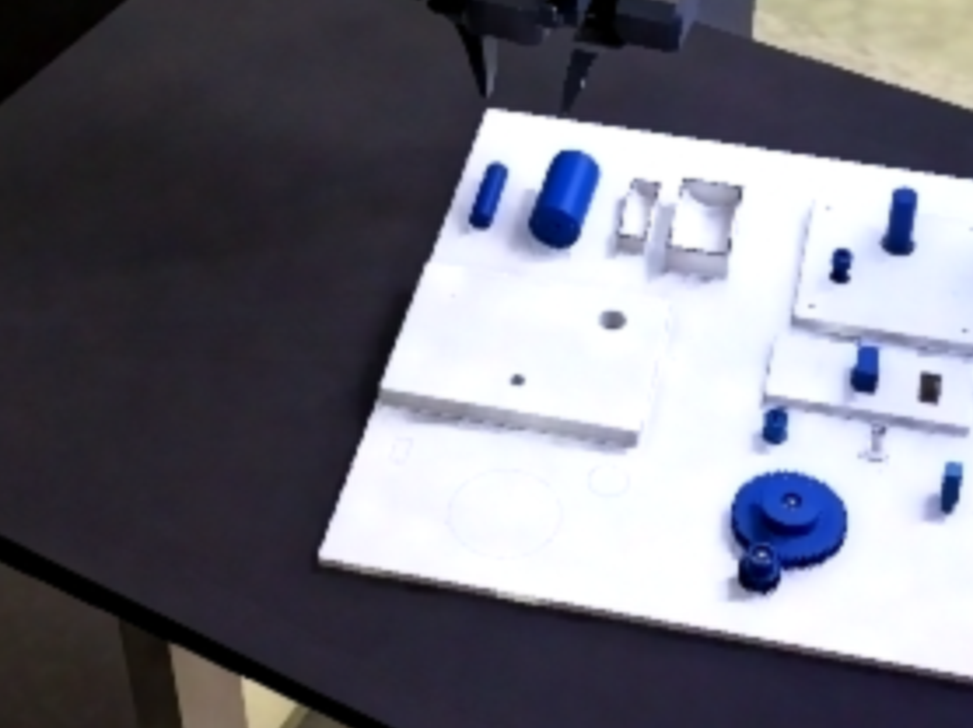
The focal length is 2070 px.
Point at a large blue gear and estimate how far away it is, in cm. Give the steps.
Location: (799, 537)
Edges: (731, 519), (847, 519)
Apparent span = 847 - 731 = 116 px
True span ≈ 6.2 cm
Depth = focal length * true span / apparent span = 2070 * 6.2 / 116 = 110.6 cm
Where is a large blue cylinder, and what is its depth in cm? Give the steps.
Location: (554, 197)
Edges: (547, 244), (582, 151)
Apparent span = sqrt((582 - 547)^2 + (244 - 151)^2) = 99 px
True span ≈ 6.4 cm
Depth = focal length * true span / apparent span = 2070 * 6.4 / 99 = 133.8 cm
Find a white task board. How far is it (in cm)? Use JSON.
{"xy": [624, 376], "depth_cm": 117.9}
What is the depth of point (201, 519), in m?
1.118
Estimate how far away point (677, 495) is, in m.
1.130
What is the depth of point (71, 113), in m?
1.381
